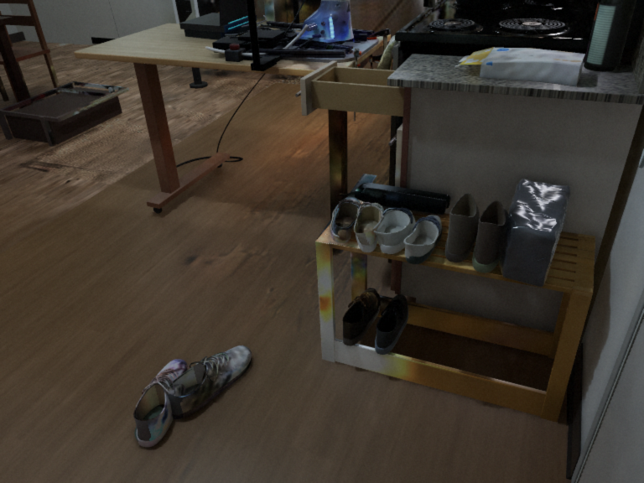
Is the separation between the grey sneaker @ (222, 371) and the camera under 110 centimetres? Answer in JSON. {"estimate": false}
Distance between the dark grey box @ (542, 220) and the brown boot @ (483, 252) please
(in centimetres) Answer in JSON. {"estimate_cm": 16}
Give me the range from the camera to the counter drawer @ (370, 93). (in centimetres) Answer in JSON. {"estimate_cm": 150}
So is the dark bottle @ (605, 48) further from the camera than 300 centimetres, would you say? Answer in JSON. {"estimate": false}
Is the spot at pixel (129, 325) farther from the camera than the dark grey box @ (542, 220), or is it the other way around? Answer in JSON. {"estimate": "spot at pixel (129, 325)"}
